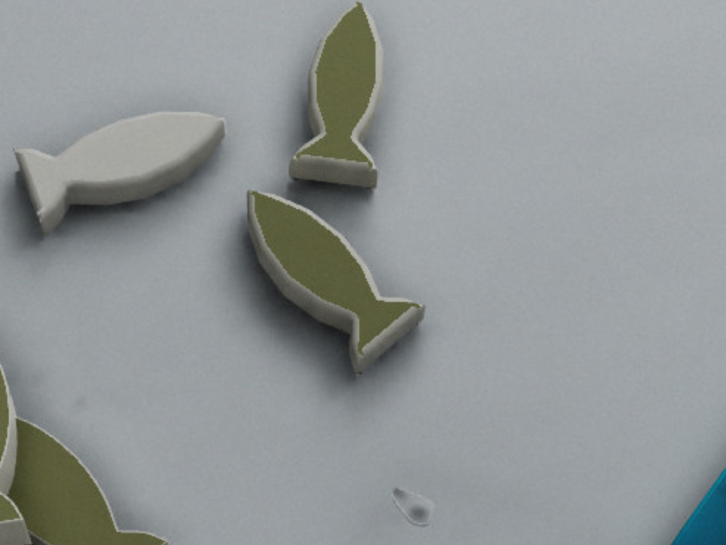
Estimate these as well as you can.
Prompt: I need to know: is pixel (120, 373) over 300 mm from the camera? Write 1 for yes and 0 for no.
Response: 1

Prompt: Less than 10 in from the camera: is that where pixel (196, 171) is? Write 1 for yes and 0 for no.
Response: 0

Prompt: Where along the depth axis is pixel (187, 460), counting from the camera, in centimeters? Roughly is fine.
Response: 37 cm

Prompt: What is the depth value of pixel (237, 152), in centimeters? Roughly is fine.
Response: 41 cm

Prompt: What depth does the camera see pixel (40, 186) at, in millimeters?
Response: 390 mm

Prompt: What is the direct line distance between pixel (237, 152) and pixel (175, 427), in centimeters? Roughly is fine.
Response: 8 cm

